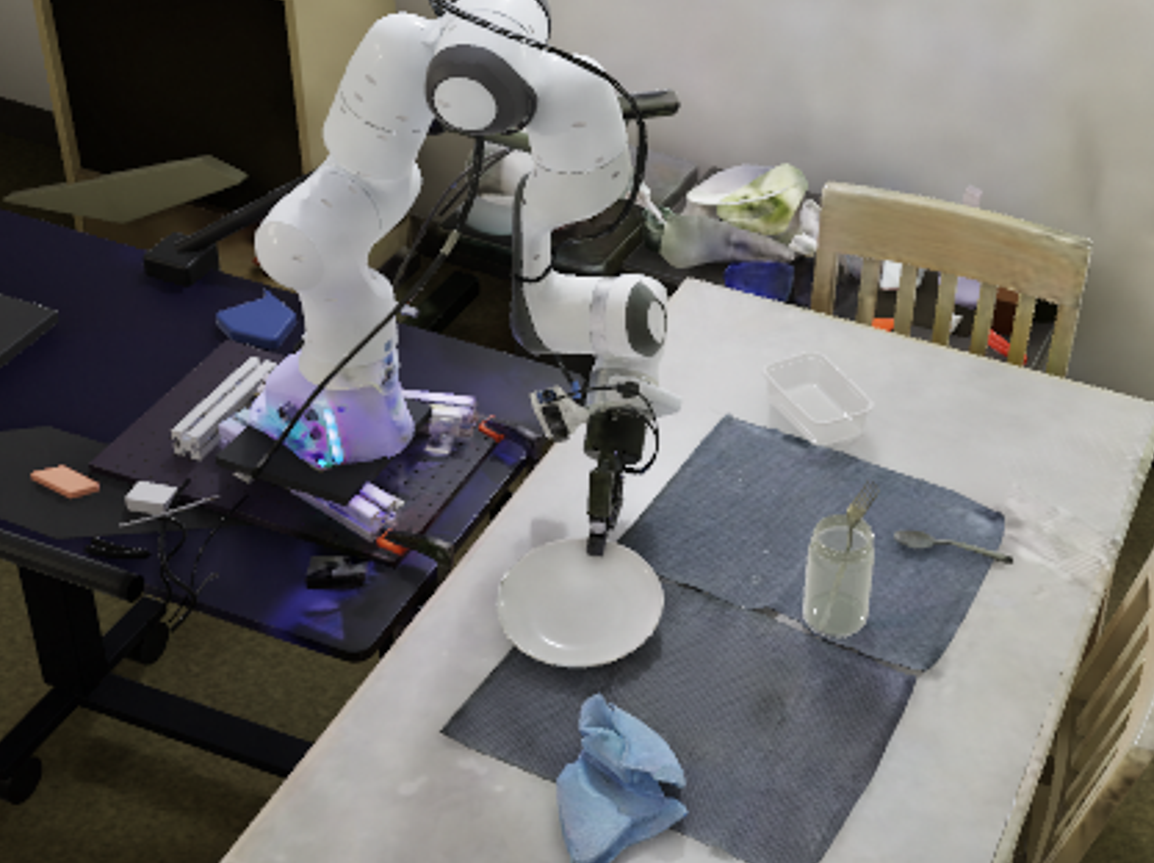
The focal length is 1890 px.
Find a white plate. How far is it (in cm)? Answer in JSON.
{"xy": [588, 609], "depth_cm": 226.8}
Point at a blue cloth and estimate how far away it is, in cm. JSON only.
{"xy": [610, 764], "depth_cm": 204.6}
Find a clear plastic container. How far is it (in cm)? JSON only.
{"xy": [809, 410], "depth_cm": 264.1}
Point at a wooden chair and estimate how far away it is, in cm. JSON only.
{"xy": [1075, 792], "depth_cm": 233.9}
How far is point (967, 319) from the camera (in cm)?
337.3
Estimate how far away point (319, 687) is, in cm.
315.6
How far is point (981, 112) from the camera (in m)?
3.529
